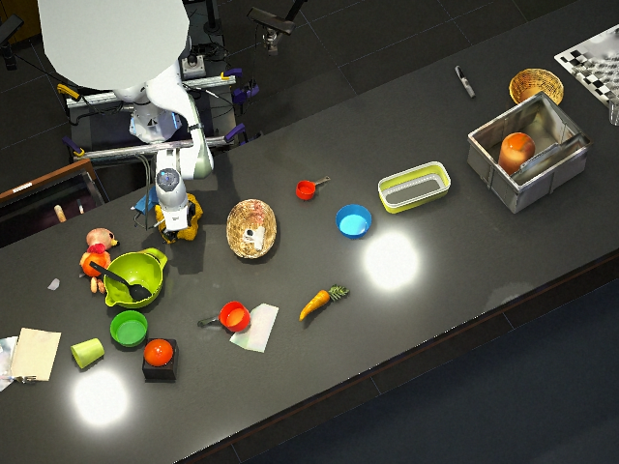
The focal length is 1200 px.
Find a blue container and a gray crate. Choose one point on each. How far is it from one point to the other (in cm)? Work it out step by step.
Blue container: pixel (360, 217), depth ≈ 402.4 cm
Gray crate: pixel (570, 159), depth ≈ 393.5 cm
Difference in the image plane ≈ 70.8 cm
Depth difference = 402.4 - 393.5 = 8.9 cm
Distance = √(difference in the image plane² + depth difference²) = √(70.8² + 8.9²) = 71.4 cm
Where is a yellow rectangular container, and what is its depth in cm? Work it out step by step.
Position in the image: (396, 192)
Opposite edges: (381, 199), (448, 175)
Span in pixels = √((448 - 381)² + (199 - 175)²) = 71 px
Real span ≈ 24.6 cm
Distance from the camera = focal length × real span / span in pixels = 1200 × 24.6 / 71 = 415.8 cm
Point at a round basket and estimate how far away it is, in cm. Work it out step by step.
Position in the image: (526, 92)
Opposite edges: (509, 86), (562, 87)
Span in pixels = √((562 - 509)² + (87 - 86)²) = 53 px
Real span ≈ 18.4 cm
Distance from the camera = focal length × real span / span in pixels = 1200 × 18.4 / 53 = 416.6 cm
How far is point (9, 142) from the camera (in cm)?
537.9
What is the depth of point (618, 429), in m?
4.570
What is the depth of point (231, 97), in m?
4.515
